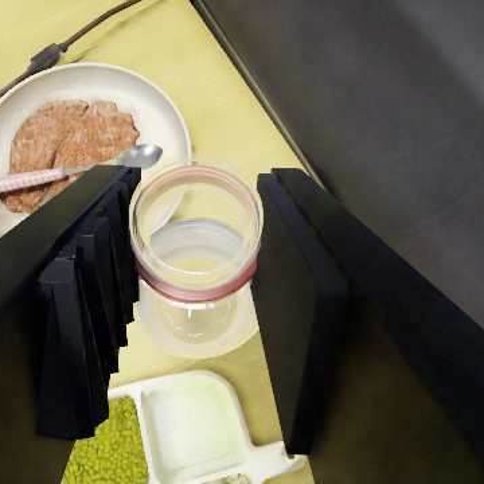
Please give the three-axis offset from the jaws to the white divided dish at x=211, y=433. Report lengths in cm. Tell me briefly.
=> Estimate: 1.1 cm right, 24.8 cm down and 12.8 cm forward.
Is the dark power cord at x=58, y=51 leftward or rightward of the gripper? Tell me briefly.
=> Left for the dark power cord at x=58, y=51.
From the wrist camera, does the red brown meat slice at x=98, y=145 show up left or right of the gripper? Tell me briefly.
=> I'm going with left.
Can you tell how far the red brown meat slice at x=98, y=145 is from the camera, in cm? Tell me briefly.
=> Depth: 35.4 cm.
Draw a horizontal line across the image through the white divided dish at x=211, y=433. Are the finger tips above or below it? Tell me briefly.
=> In the image, the finger tips are above the white divided dish at x=211, y=433.
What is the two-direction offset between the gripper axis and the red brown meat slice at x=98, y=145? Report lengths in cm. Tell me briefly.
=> Shift 10.3 cm left and 3.3 cm down.
